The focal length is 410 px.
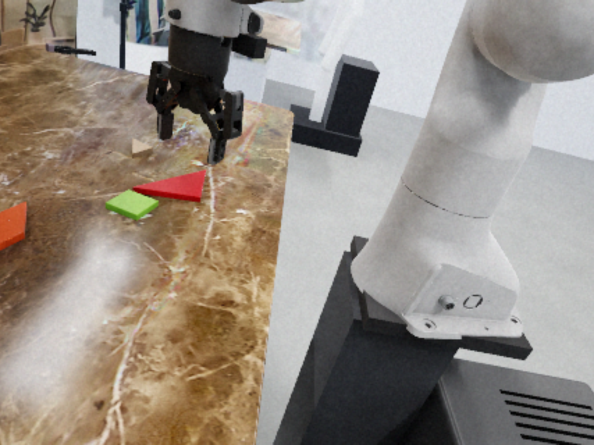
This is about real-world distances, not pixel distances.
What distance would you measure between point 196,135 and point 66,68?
42.7 cm

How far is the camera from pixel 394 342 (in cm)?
50.7

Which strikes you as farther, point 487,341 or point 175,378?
point 487,341

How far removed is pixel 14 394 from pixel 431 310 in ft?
1.351

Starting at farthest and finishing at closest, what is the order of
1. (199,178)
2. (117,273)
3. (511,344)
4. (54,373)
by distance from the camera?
(199,178)
(511,344)
(117,273)
(54,373)

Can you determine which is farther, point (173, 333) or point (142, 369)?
point (173, 333)

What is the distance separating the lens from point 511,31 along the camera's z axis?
0.979 feet

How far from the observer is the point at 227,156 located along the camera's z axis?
783 mm

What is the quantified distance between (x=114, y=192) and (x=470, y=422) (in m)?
0.562

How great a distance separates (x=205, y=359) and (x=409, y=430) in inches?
14.63

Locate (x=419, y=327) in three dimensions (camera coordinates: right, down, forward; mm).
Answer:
(138, 118, 466)

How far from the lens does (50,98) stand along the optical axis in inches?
32.14

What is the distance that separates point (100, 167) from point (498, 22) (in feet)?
1.848

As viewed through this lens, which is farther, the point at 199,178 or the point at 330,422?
the point at 199,178

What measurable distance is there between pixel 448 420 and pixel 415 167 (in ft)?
1.043

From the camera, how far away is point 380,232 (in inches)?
19.68

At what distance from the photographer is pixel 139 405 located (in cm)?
33.5

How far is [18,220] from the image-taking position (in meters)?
0.474

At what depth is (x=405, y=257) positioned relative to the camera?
466 mm

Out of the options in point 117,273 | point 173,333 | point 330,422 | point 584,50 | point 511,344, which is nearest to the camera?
point 584,50

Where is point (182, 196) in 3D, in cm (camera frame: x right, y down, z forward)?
(-16.9, -3.8, 61.0)

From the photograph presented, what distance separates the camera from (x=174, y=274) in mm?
475

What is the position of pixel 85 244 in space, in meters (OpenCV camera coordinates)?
(-0.247, 0.025, 0.482)
